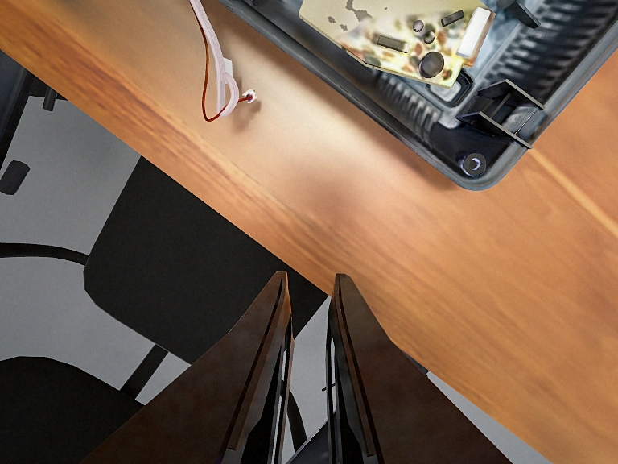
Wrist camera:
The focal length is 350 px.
distance to pixel column 17, row 406 minus distance to pixel column 316, row 48 = 27.4 centimeters
true distance pixel column 235, row 103 to pixel column 567, row 51 = 18.1 centimeters
depth reading for pixel column 53, row 432 = 47.4 centimeters
pixel column 574, row 92 distance to camera = 17.8 centimeters
pixel column 235, row 103 depth estimate = 19.2 centimeters
